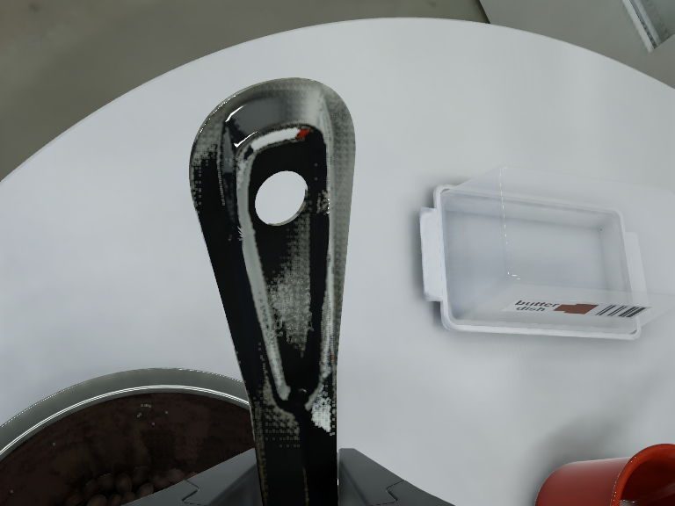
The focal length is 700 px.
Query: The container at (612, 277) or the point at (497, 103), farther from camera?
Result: The point at (497, 103) lies farther out.
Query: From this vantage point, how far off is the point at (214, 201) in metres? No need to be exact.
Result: 0.11 m.
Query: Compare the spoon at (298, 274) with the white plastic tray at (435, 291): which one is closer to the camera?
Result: Pretty sure it's the spoon.
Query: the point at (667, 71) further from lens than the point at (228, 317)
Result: yes
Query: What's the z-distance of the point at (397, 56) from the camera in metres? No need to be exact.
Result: About 0.51 m.
